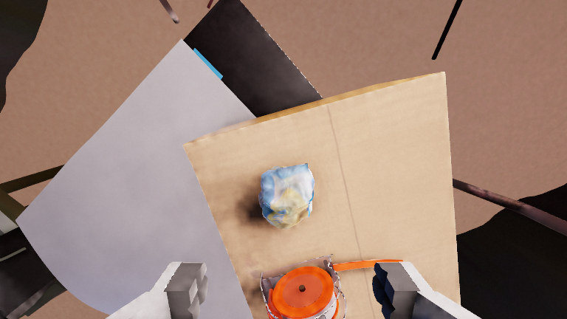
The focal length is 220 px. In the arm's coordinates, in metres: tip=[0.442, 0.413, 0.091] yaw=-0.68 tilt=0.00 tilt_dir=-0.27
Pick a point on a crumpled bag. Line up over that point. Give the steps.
Crumpled bag: pixel (281, 193)
Spot straight below the gripper: (287, 212)
Offset right in the picture ≈ -0.004 m
Offset up in the picture ≈ 0.014 m
Picture right, in the arm's axes = (cos(yaw), sin(yaw)) = (cos(-0.68), sin(-0.68)) = (0.778, -0.629)
Picture up, in the arm's axes = (-sin(yaw), cos(yaw)) = (0.629, 0.778)
Move = offset right × picture right + offset up × picture up = -0.004 × (0.778, -0.629) + 0.014 × (0.629, 0.778) = (0.006, 0.013) m
Goal = tip + move = (0.442, 0.413) + (0.006, 0.013) = (0.448, 0.426) m
Distance to move = √(0.006² + 0.013²) = 0.014 m
Lined up before moving (within 0.02 m)? 0.014 < 0.02, so yes
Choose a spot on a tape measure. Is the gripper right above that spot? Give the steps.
Tape measure: pixel (294, 286)
Spot straight below the gripper: (287, 212)
Offset right in the picture ≈ 0.007 m
Offset up in the picture ≈ -0.082 m
Picture right, in the arm's axes = (cos(yaw), sin(yaw)) = (cos(-0.68), sin(-0.68)) = (0.778, -0.629)
Picture up, in the arm's axes = (-sin(yaw), cos(yaw)) = (0.629, 0.778)
Move = offset right × picture right + offset up × picture up = 0.007 × (0.778, -0.629) + (-0.082) × (0.629, 0.778) = (-0.046, -0.068) m
Goal = tip + move = (0.442, 0.413) + (-0.046, -0.068) = (0.396, 0.345) m
Distance to move = √((-0.046)² + (-0.068)²) = 0.082 m
Lined up (within 0.02 m)? 0.082 ≥ 0.02, so no
